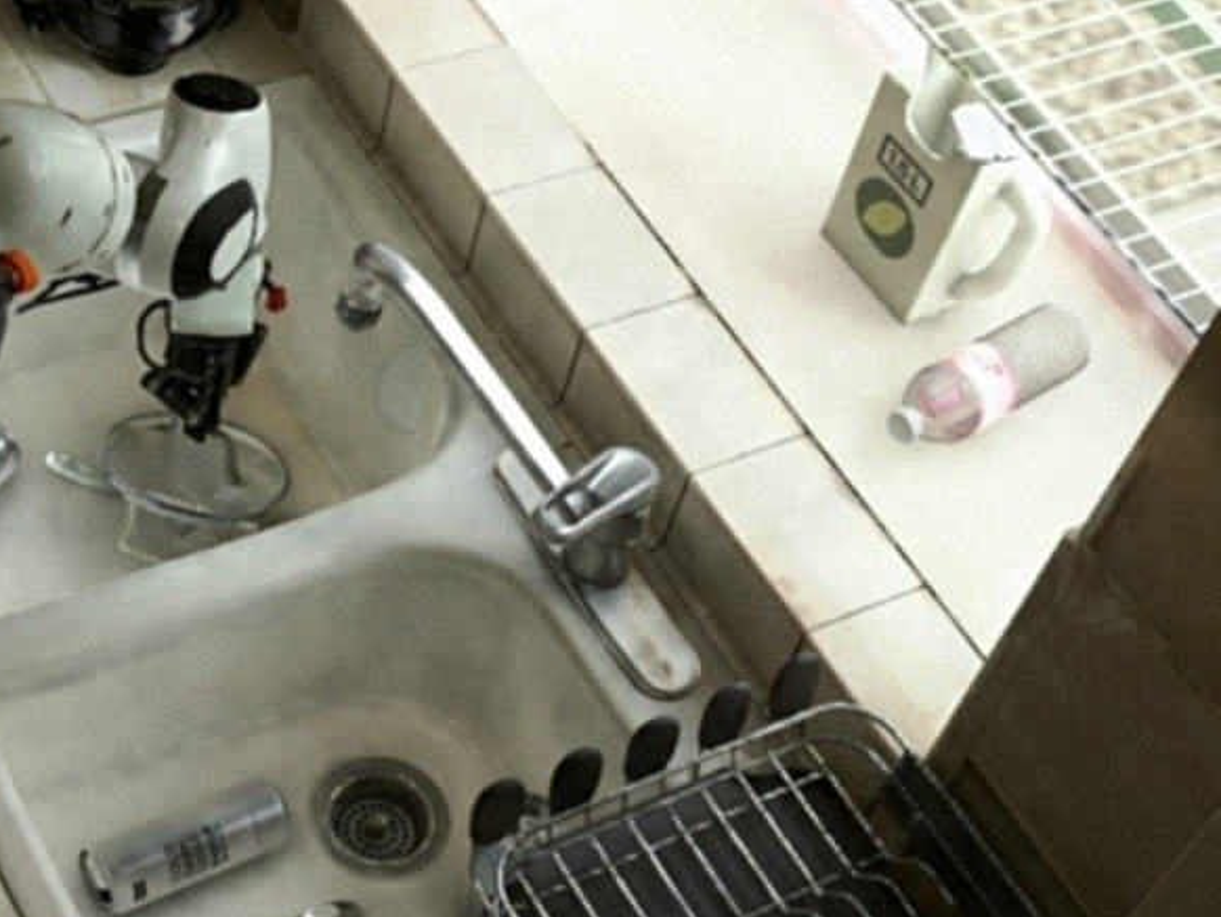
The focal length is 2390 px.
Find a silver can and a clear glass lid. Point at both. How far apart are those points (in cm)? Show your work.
Silver can: at (263, 815), depth ≈ 180.7 cm
Clear glass lid: at (204, 483), depth ≈ 204.0 cm
Gap across the image ≈ 27.0 cm
Depth gap = 204.0 - 180.7 = 23.3 cm
Distance = √(gap across the image² + depth gap²) = √(27.0² + 23.3²) = 35.7 cm
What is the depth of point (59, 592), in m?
2.023
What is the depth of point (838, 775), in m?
1.714
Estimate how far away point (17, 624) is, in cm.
170.0
